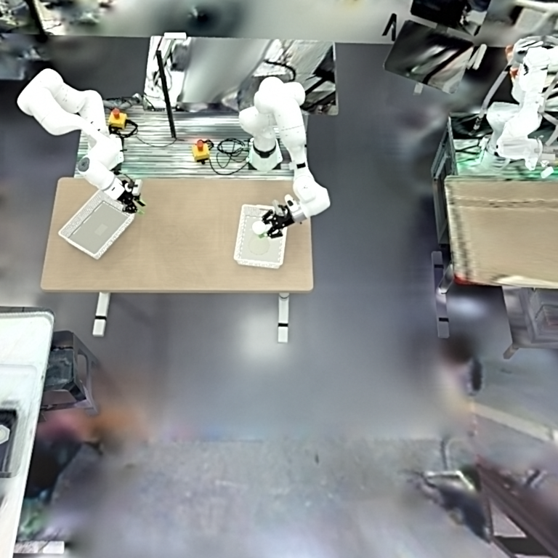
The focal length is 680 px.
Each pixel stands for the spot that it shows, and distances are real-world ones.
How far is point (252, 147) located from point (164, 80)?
563 mm

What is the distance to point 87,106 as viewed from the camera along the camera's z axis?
318.8 cm

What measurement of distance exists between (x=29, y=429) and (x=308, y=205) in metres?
1.466

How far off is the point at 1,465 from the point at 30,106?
1451 mm

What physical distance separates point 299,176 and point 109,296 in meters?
1.423

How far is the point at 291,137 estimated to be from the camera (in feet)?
9.431

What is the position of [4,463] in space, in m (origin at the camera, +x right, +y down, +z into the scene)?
(-1.070, 0.721, 2.672)

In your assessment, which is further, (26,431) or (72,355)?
(72,355)

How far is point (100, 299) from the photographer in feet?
12.386

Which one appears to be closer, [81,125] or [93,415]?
[81,125]

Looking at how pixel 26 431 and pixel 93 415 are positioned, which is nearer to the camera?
pixel 26 431

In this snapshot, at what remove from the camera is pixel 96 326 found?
369.8 centimetres

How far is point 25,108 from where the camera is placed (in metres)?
2.926

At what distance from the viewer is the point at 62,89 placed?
9.942 ft

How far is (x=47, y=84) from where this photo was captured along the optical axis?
287.8cm

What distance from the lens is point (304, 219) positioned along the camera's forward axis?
2999 mm

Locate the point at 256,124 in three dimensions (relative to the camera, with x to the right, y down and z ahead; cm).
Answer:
(-10.4, -72.8, 322.8)
